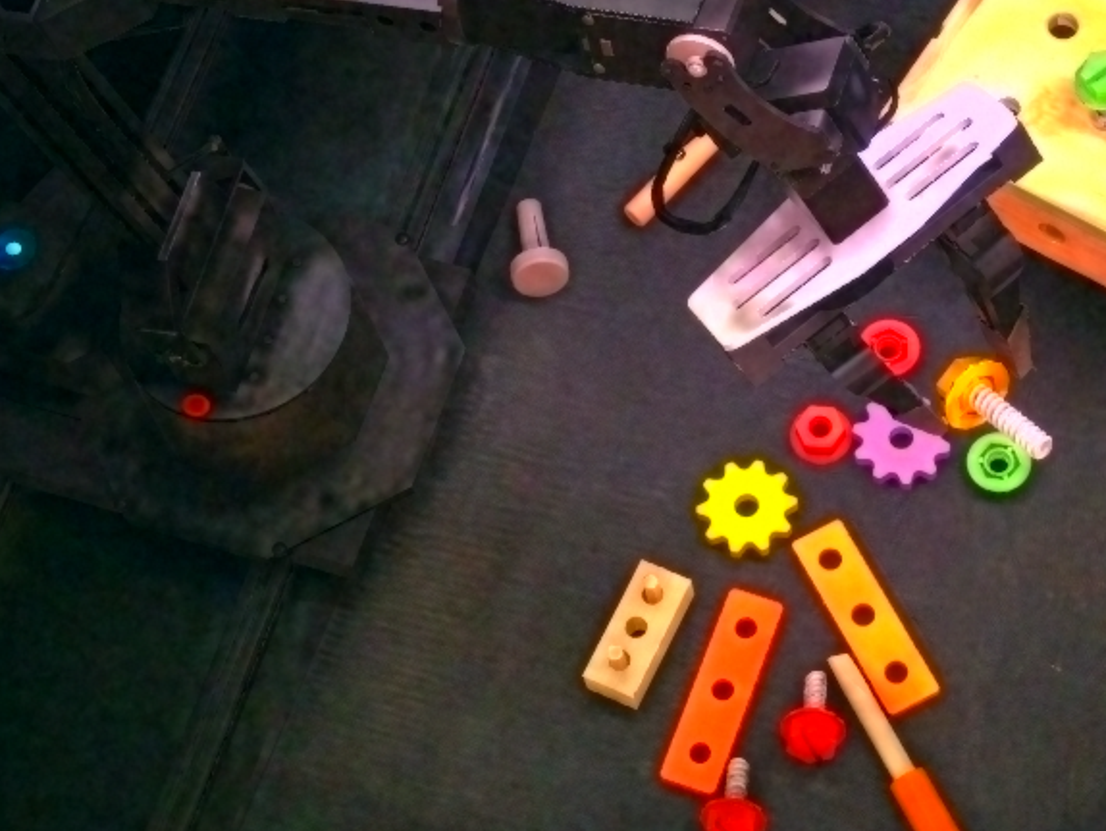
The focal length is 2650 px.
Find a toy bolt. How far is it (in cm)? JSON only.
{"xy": [977, 380], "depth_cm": 112.9}
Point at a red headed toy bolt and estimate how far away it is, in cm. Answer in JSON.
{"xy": [798, 729], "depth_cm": 135.1}
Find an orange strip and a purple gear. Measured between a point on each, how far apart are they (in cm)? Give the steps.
Orange strip: pixel (893, 648), depth ~ 139.1 cm
Purple gear: pixel (918, 452), depth ~ 143.6 cm
Gap across the image ~ 10.2 cm
Depth gap = 143.6 - 139.1 = 4.5 cm
Distance = sqrt(gap across the image**2 + depth gap**2) = sqrt(10.2**2 + 4.5**2) = 11.1 cm
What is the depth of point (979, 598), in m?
1.406
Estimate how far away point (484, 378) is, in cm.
148.7
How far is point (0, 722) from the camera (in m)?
1.420
